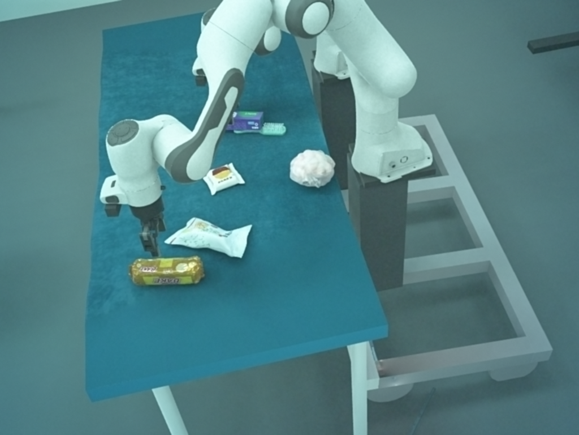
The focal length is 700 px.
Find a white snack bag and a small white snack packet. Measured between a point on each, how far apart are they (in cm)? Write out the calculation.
White snack bag: at (232, 246), depth ≈ 176.5 cm
Small white snack packet: at (229, 175), depth ≈ 197.8 cm
Gap across the image ≈ 19.2 cm
Depth gap = 197.8 − 176.5 = 21.3 cm
Distance = √(gap across the image² + depth gap²) = √(19.2² + 21.3²) = 28.7 cm
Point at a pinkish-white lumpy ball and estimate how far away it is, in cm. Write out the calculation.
Location: (317, 165)
Opposite edges: (290, 165), (333, 170)
Span in pixels = √((333 − 290)² + (170 − 165)²) = 43 px
Real span ≈ 11.7 cm
Depth = focal length × real span ÷ span in pixels = 700 × 11.7 ÷ 43 = 190.5 cm
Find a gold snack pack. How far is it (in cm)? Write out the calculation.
Location: (165, 274)
Opposite edges: (128, 273), (202, 269)
Span in pixels = √((202 − 128)² + (273 − 269)²) = 74 px
Real span ≈ 19.1 cm
Depth = focal length × real span ÷ span in pixels = 700 × 19.1 ÷ 74 = 180.7 cm
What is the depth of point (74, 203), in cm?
304.5
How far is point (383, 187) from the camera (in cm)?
196.6
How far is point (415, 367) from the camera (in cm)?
210.6
